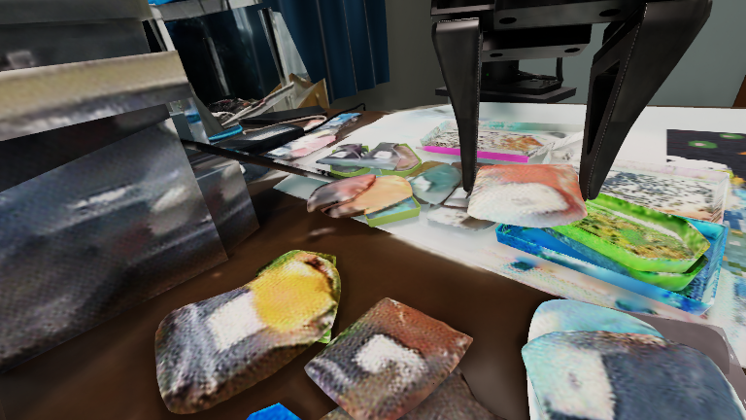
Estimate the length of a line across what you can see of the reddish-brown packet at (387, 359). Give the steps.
True size ≈ 6.1 cm
Opposite edges: (341, 406), (430, 317)
Apparent size = √((430 - 341)² + (406 - 317)²) = 126 px
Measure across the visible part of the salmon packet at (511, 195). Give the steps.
True size ≈ 5.1 cm
Opposite edges: (471, 195), (581, 195)
Apparent size = 581 - 471 = 110 px
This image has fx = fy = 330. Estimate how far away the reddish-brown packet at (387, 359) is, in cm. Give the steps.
Distance from the camera = focal length × true size / apparent size = 330 × 6.1 / 126 = 16.0 cm
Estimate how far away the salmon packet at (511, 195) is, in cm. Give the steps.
Distance from the camera = focal length × true size / apparent size = 330 × 5.1 / 110 = 15.3 cm
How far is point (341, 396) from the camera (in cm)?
13.7
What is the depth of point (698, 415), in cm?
10.6
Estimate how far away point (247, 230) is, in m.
0.27
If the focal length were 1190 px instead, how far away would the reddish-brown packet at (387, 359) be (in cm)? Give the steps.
Distance from the camera = focal length × true size / apparent size = 1190 × 6.1 / 126 = 57.6 cm
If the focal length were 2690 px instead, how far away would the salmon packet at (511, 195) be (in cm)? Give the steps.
Distance from the camera = focal length × true size / apparent size = 2690 × 5.1 / 110 = 124.7 cm
